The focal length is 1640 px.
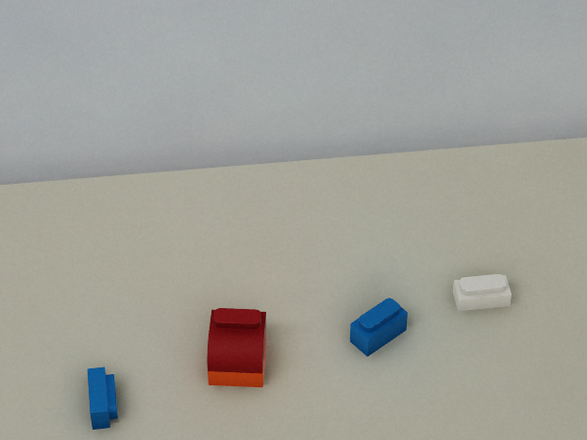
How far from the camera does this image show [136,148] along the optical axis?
3.413ft

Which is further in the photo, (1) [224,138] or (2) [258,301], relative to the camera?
(1) [224,138]

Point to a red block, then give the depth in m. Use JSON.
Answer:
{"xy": [235, 329], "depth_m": 0.915}

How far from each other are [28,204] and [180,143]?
10.3 centimetres

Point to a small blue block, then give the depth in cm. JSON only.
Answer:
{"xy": [108, 401], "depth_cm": 90.1}

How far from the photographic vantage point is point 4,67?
0.982 metres

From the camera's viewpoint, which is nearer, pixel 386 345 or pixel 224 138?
pixel 386 345

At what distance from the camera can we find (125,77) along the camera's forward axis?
3.272 ft

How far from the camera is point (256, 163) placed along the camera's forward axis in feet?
3.481

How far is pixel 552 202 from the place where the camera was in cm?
102.6

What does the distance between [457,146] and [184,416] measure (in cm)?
27.9

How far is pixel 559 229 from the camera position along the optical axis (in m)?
1.010

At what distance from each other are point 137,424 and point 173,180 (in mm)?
192

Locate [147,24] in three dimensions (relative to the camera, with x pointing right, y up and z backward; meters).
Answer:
(-0.087, 0.116, -0.970)

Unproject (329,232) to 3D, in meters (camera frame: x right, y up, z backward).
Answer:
(0.022, -0.008, -1.008)

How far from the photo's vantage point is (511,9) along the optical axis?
3.251 ft

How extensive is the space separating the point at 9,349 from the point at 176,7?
0.726 ft

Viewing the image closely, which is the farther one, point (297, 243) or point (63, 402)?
point (297, 243)

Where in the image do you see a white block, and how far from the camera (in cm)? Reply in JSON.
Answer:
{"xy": [479, 293], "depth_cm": 95.8}

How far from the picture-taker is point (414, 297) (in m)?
0.971
